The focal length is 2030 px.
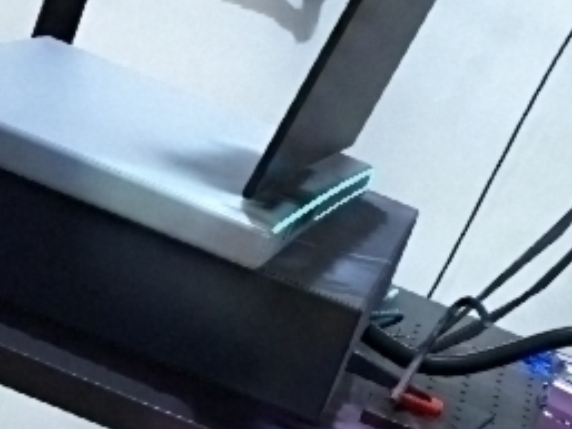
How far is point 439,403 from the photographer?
1424 mm

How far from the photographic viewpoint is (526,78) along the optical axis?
8.828 ft

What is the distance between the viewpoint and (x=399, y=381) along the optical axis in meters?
1.415

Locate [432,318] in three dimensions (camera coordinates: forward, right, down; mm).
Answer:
(1764, 128, 91)

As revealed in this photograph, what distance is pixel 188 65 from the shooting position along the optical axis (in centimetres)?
267.0

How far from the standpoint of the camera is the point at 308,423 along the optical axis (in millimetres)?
1341

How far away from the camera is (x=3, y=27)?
8.700ft

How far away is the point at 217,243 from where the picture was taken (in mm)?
1294

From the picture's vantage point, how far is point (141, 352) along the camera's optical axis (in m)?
1.332

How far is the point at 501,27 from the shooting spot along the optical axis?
2674mm

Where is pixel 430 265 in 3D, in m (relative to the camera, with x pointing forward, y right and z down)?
(2.745, 0.195, 0.069)
